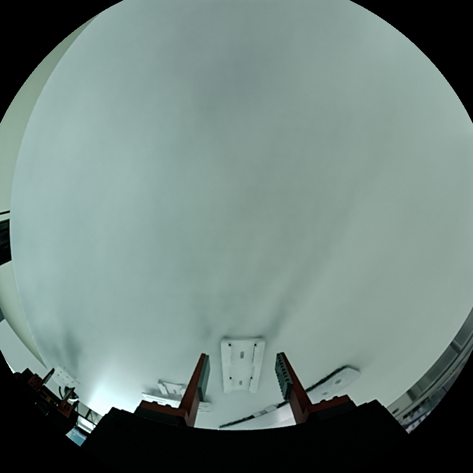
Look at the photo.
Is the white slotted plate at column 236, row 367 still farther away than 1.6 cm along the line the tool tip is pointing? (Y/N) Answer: Y
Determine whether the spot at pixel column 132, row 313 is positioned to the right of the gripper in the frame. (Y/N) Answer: N
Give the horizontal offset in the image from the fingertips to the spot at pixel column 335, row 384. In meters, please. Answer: 0.141 m right
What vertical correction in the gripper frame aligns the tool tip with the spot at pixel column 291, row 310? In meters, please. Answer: 0.045 m up
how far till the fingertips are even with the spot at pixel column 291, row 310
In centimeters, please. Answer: 1.4 cm
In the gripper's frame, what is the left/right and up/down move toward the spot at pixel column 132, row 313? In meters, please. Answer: 0.107 m left, then 0.034 m up
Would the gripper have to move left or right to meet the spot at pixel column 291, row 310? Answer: right
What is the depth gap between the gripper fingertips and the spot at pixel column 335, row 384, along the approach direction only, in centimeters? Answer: 4.6 cm
